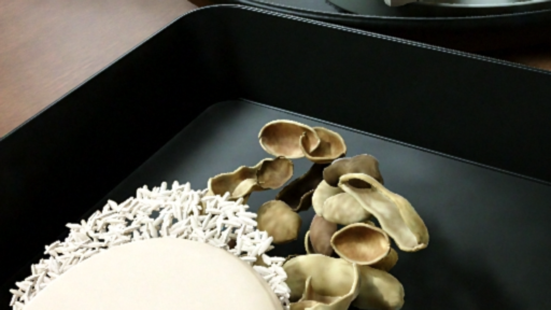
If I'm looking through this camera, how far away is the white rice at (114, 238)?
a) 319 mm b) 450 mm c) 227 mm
c) 227 mm
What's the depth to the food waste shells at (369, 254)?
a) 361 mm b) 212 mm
b) 212 mm
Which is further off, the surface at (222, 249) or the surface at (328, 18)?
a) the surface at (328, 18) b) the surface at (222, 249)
a) the surface at (328, 18)
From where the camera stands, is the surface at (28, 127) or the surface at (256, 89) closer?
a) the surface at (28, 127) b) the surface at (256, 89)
a) the surface at (28, 127)
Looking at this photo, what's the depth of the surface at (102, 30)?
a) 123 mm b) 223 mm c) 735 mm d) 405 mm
d) 405 mm
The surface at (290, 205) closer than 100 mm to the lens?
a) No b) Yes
a) No
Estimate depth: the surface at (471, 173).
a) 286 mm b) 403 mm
a) 286 mm
